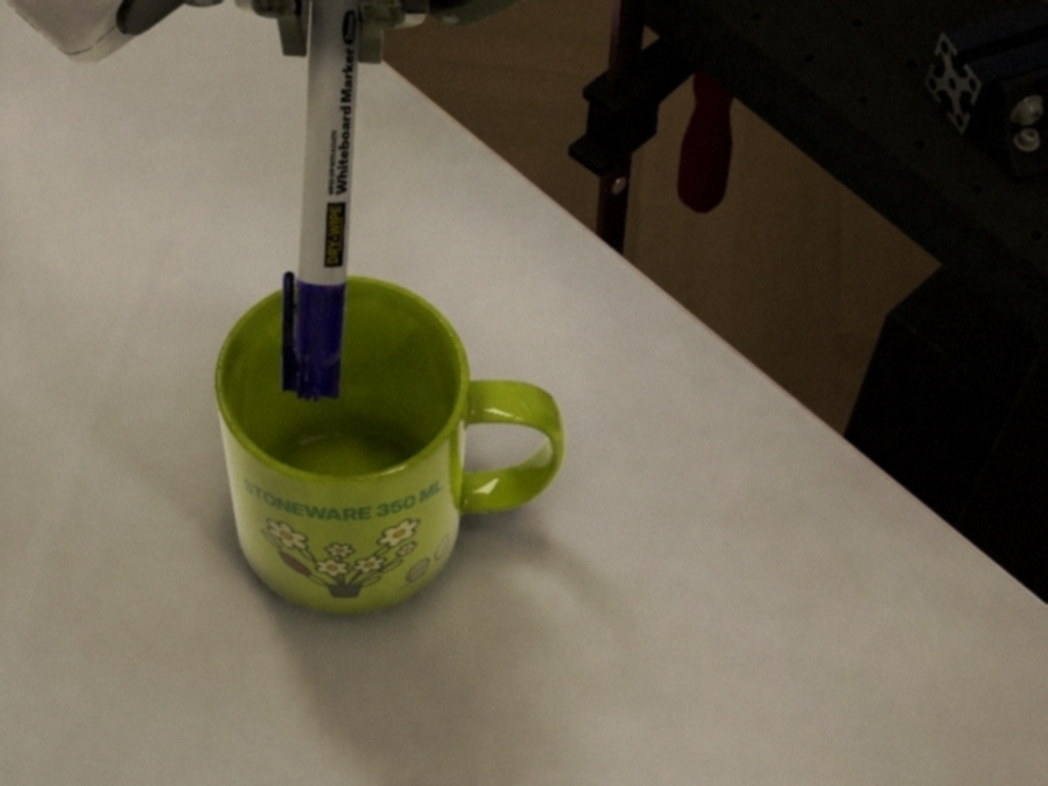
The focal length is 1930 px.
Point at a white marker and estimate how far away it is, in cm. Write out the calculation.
Pixel: (333, 161)
Edges: (304, 140), (353, 143)
Apparent span = √((353 − 304)² + (143 − 140)²) = 49 px
Actual span ≈ 1.5 cm
Distance from the camera = focal length × actual span ÷ apparent span = 1930 × 1.5 ÷ 49 = 59.1 cm
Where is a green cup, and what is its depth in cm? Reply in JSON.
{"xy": [335, 493], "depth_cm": 63.4}
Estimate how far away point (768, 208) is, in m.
1.763
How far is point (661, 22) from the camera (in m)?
0.839
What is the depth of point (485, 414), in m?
0.664
